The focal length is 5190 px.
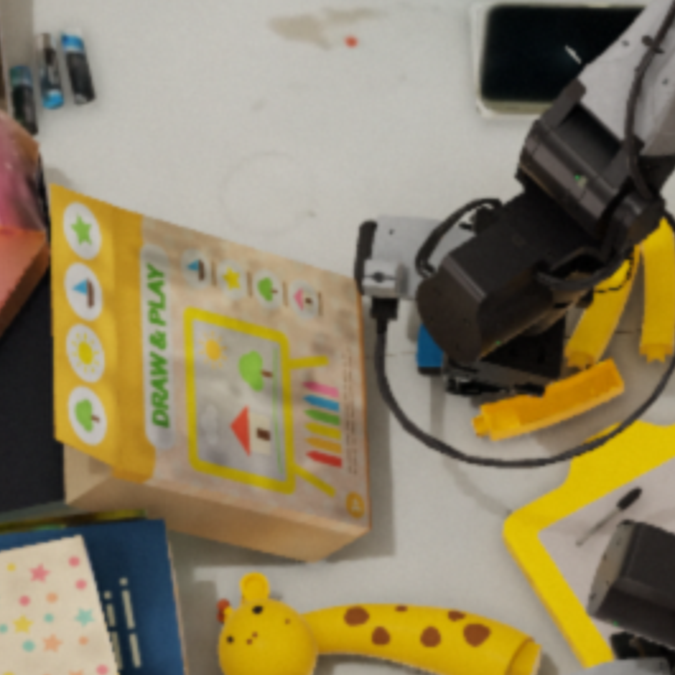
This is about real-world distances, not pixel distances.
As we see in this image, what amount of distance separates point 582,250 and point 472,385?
209 mm

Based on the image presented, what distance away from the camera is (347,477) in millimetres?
3144

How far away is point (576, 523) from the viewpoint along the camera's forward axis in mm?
3170

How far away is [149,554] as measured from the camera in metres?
3.075

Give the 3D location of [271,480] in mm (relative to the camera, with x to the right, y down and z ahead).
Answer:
(-40, 85, 3107)

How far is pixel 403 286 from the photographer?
3.124 m

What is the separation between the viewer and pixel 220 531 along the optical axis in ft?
10.269

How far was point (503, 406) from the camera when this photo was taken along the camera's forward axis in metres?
3.211

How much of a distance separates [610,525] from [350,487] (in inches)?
6.40

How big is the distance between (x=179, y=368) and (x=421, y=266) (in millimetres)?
161

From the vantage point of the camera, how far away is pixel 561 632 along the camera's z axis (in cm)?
315.4

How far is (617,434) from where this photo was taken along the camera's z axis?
10.007 ft

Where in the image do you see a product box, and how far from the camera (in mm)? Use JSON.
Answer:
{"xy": [187, 434], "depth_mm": 3081}

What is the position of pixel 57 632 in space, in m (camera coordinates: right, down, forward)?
(-0.164, 0.173, 3.045)
